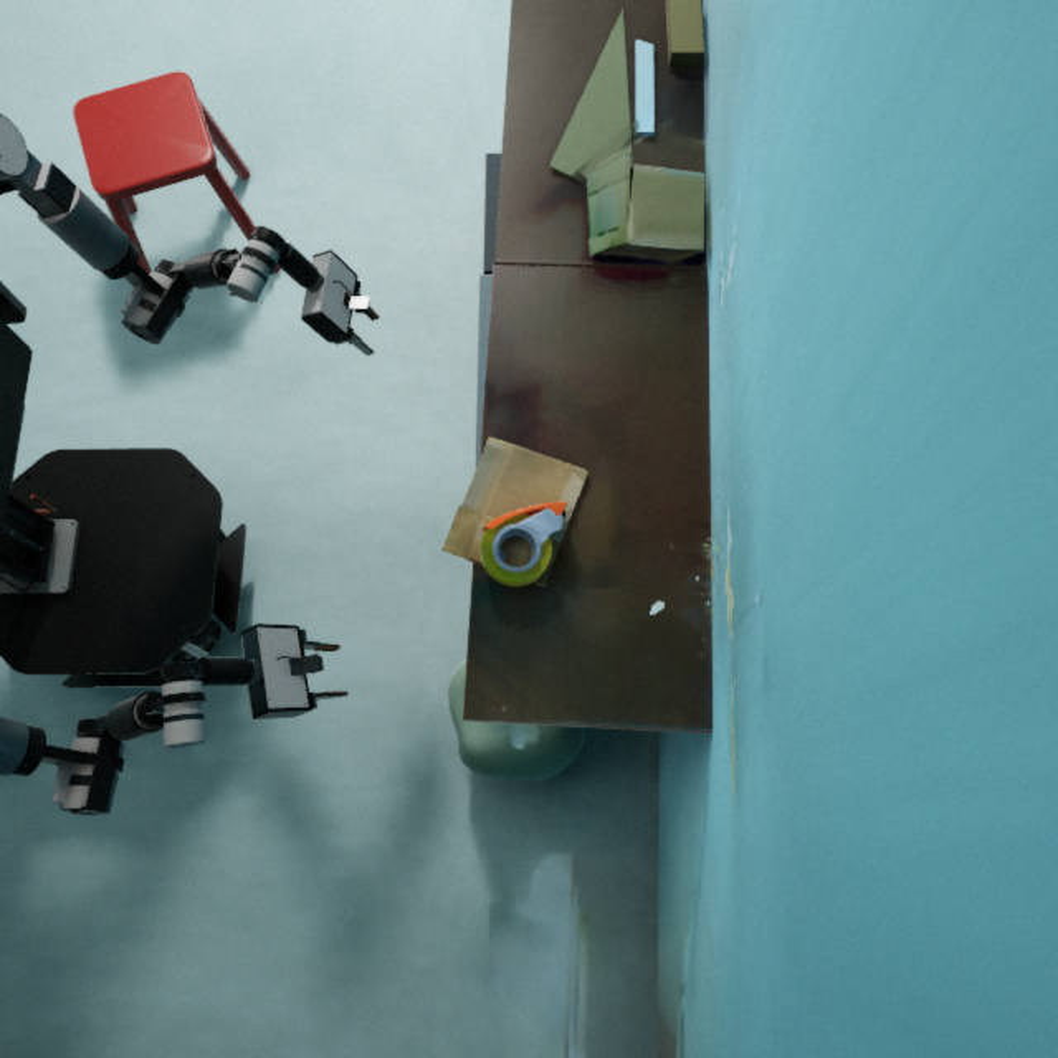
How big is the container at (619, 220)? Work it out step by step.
True size ~ 22.1 cm
Edges: (588, 207), (703, 207)
Size in pixels = 703 - 588 = 115 px
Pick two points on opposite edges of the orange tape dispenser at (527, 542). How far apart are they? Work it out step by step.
True size ~ 11.8 cm
Edges: (517, 511), (539, 576)
Size in pixels = sqrt((539 - 517)**2 + (576 - 511)**2) = 69 px
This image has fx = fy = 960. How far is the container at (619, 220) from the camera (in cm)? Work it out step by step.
Distance from the camera = focal length * true size / size in pixels = 960 * 22.1 / 115 = 184.5 cm
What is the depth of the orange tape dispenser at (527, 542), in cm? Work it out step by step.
Distance from the camera = focal length * true size / size in pixels = 960 * 11.8 / 69 = 164.2 cm
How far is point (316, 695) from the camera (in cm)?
156.3
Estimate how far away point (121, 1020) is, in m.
2.155
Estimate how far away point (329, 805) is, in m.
2.293
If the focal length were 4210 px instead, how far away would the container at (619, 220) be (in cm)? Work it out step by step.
Distance from the camera = focal length * true size / size in pixels = 4210 * 22.1 / 115 = 809.1 cm
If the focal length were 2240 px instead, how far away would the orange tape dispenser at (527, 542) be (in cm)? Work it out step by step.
Distance from the camera = focal length * true size / size in pixels = 2240 * 11.8 / 69 = 383.1 cm
